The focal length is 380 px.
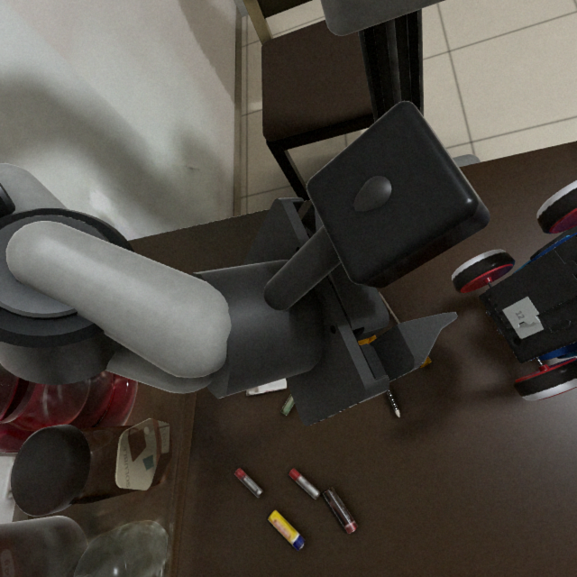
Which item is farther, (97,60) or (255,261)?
(97,60)

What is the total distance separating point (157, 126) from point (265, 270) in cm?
116.5

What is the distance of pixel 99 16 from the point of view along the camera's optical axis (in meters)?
0.98

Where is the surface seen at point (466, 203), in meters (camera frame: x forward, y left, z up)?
(0.098, -0.046, 0.022)

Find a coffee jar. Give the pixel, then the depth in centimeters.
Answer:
(52, 475), 38.7 centimeters

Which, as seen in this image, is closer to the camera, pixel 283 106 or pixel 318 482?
pixel 318 482

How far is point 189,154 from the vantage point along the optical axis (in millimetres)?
1320

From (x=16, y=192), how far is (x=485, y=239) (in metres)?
0.50

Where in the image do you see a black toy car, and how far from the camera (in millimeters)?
(549,326), 262 millimeters

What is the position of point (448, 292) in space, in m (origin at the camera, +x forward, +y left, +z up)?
(0.493, -0.207, -0.005)

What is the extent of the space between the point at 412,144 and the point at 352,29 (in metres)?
0.48

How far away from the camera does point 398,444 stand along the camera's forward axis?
1.502 ft

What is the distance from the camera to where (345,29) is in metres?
0.49

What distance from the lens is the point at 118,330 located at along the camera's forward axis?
0.433 feet

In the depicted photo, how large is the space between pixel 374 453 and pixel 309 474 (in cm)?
8.7

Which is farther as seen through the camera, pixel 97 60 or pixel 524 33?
pixel 524 33

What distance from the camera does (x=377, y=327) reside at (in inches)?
6.66

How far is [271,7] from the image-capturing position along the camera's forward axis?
1187mm

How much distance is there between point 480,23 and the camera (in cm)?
155.8
